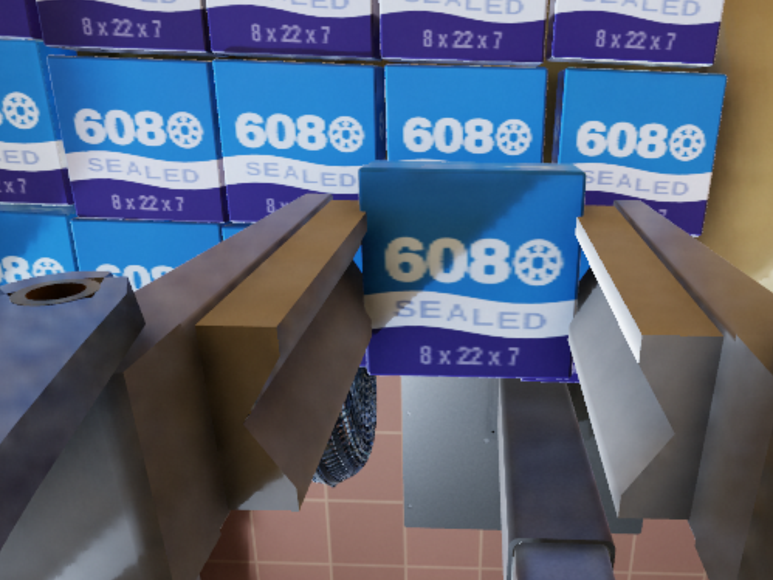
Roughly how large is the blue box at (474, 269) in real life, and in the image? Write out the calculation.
Actual span ≈ 3.6 cm
Endpoints: (362, 267), (579, 271)
Span in pixels = sqrt((579 - 362)^2 + (271 - 267)^2) = 217 px
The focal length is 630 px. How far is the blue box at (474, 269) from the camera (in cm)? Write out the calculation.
Distance from the camera = focal length * actual span / span in pixels = 630 * 3.6 / 217 = 10.5 cm
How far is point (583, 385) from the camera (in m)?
0.09
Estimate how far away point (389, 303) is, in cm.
10.6
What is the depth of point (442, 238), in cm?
10.2
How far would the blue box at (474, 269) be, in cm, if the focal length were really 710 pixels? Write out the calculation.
Distance from the camera = focal length * actual span / span in pixels = 710 * 3.6 / 217 = 11.8 cm
